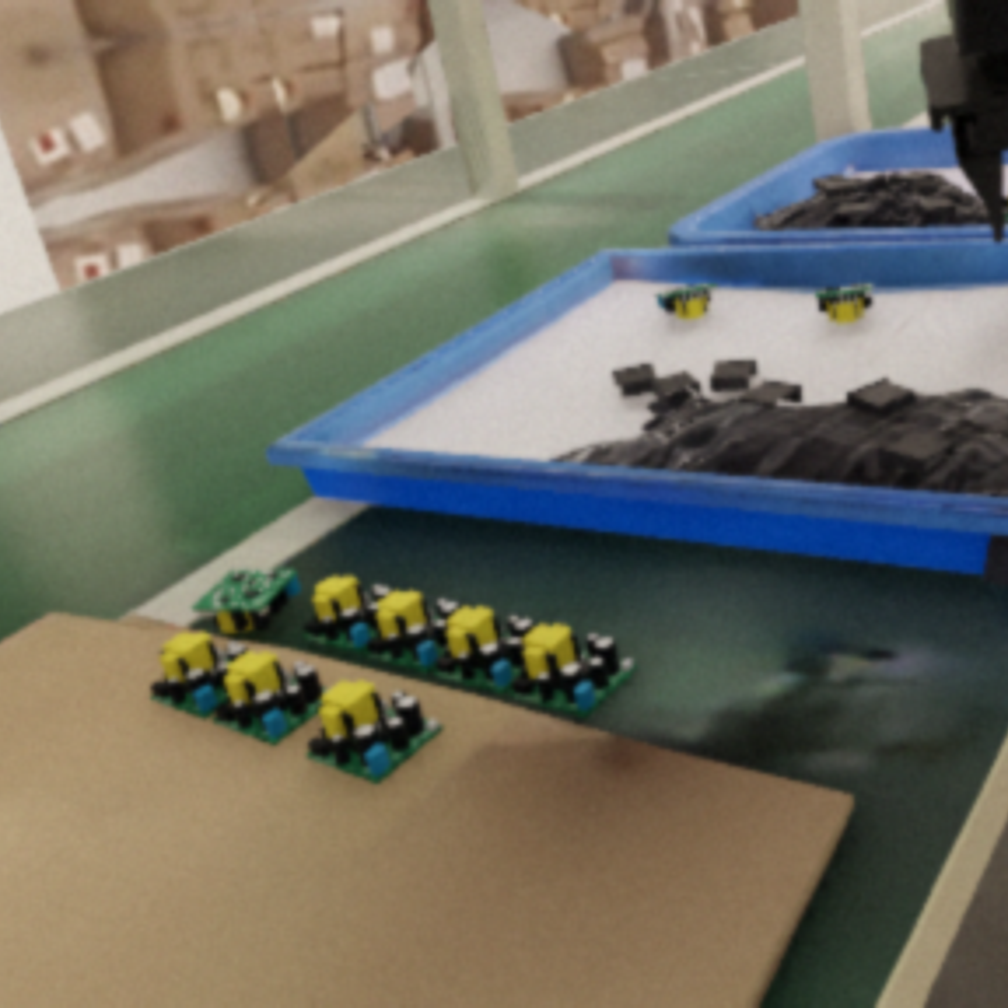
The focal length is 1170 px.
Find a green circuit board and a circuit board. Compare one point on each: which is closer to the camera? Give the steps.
Green circuit board: at (225, 603), depth ~ 49.4 cm
Circuit board: at (572, 673), depth ~ 40.5 cm
Depths: 40.5 < 49.4
Closer: circuit board
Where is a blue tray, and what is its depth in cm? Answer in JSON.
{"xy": [820, 519], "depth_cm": 45.9}
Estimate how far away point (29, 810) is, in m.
0.400
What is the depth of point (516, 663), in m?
0.436
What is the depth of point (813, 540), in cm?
46.7
